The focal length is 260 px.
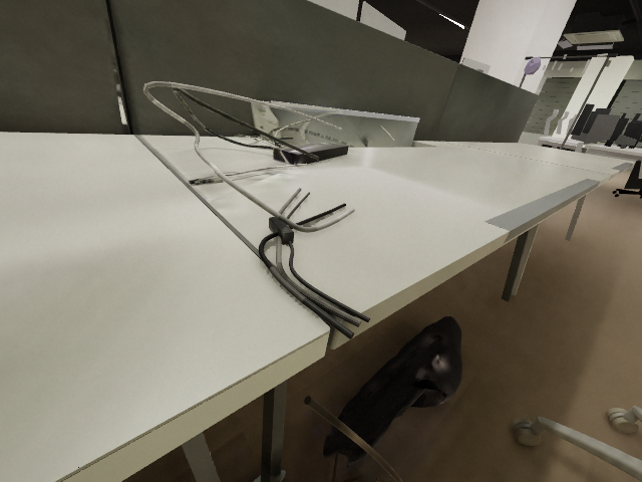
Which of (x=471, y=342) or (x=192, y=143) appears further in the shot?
(x=471, y=342)

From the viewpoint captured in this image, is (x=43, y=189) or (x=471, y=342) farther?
(x=471, y=342)

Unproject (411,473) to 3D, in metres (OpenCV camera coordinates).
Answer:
(0.241, 0.626, 0.729)

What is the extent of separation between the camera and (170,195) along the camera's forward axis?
33.6 cm

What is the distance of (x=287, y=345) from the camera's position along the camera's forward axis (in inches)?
6.19

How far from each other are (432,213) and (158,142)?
633mm

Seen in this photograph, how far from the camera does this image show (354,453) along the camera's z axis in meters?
0.669

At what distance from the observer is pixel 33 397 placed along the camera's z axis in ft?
0.363

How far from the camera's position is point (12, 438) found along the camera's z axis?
97 mm

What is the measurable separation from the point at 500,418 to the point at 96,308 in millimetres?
1181

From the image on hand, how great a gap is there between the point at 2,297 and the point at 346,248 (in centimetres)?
25.8

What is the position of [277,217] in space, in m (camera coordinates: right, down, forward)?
(-0.048, -0.025, 0.282)

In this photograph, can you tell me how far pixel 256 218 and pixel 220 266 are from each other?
0.106 m

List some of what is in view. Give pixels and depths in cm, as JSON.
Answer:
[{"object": "grey cable", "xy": [151, 99], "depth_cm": 33.5}]

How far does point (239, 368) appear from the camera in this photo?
14.0 centimetres

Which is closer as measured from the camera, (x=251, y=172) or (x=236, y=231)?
(x=236, y=231)

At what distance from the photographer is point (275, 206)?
35.3 centimetres

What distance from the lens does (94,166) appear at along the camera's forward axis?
0.399 m
